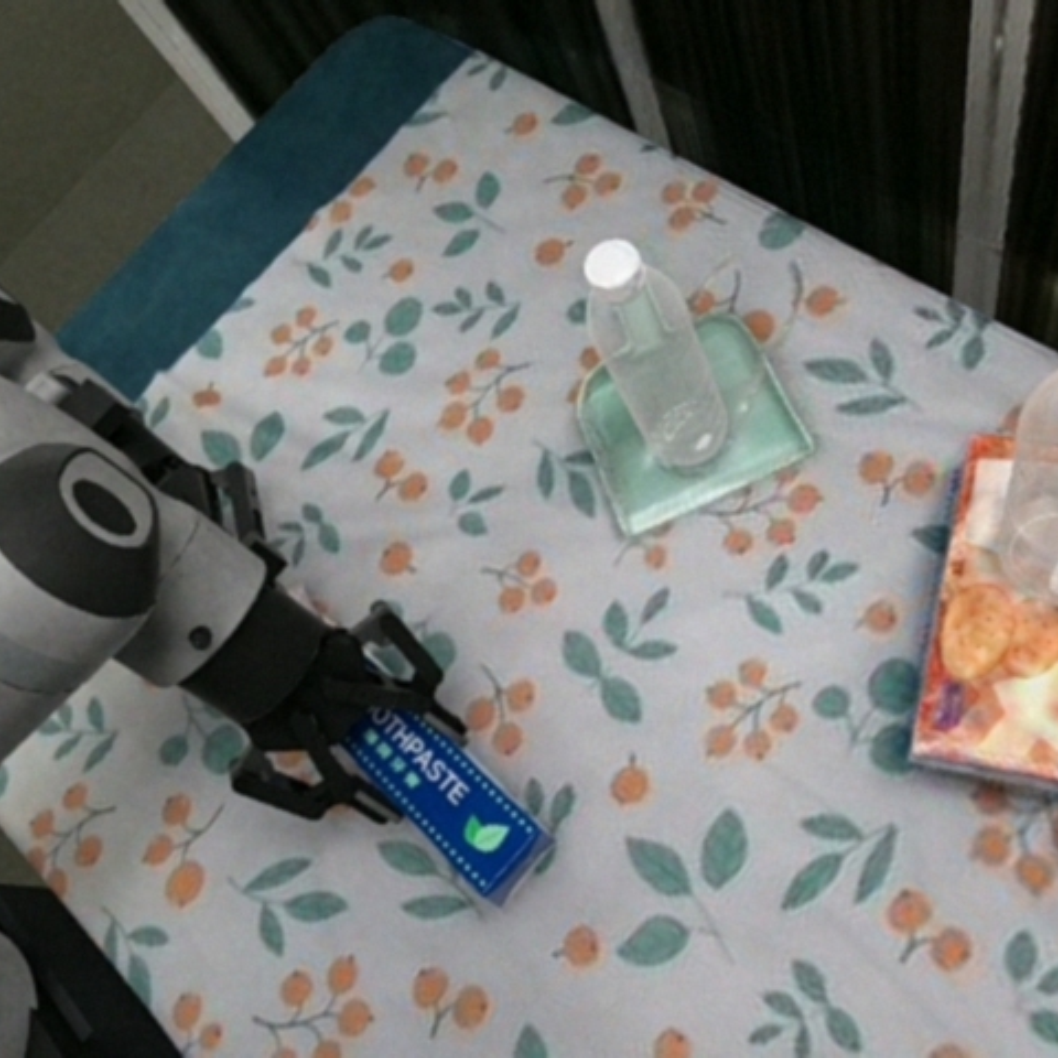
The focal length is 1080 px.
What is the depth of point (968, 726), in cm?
60.3
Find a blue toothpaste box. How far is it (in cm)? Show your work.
Location: (459, 810)
Edges: (416, 826), (480, 762)
Apparent size = √((480 − 416)² + (826 − 762)²) = 91 px
Real size ≈ 5.3 cm
Depth = focal length × real size ÷ apparent size = 1080 × 5.3 ÷ 91 = 62.9 cm
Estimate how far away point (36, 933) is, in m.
0.746
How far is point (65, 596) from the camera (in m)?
0.441
